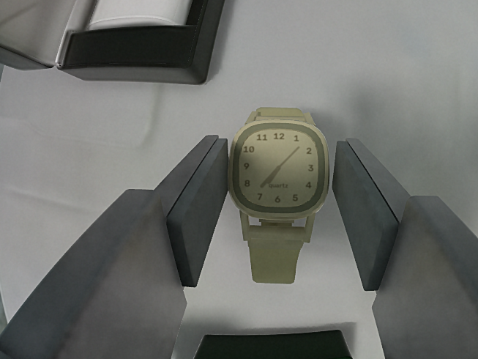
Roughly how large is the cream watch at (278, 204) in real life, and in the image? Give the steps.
Real size ≈ 6.8 cm
Edge pixels: (278, 107), (278, 283)
Size in pixels = 283 − 107 = 176 px
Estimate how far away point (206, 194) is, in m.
0.065
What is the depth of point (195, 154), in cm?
7.4
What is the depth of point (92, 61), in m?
0.137
